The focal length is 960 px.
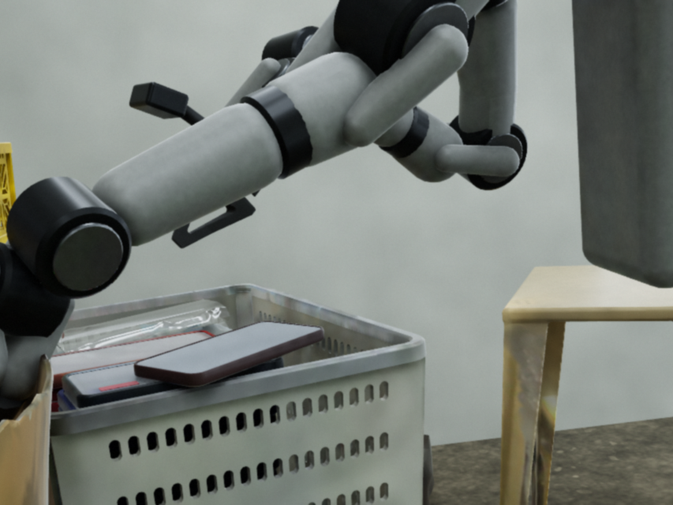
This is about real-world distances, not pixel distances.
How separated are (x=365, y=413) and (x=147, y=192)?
0.908 feet

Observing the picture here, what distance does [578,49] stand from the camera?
0.929 meters

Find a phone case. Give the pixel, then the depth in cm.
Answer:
[168,366], 71.9 cm

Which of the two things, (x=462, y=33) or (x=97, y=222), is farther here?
(x=462, y=33)

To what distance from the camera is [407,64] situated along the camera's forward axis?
2.191ft

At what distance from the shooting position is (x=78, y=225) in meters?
0.590

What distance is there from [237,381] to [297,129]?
197 millimetres

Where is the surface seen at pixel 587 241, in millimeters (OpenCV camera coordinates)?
(248, -11, 954)

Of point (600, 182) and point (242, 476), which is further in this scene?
point (600, 182)

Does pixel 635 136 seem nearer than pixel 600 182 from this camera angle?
Yes

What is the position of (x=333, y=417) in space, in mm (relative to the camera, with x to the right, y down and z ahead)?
(-3, 131, 769)

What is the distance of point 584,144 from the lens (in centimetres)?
93.8

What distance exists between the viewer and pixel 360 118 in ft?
2.195

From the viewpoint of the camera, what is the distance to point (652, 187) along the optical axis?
81.7 centimetres

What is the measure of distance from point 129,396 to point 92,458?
0.051 meters

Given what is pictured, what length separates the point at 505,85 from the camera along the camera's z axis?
3.628ft

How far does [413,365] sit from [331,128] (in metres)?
0.230

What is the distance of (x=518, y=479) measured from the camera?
174.2 centimetres
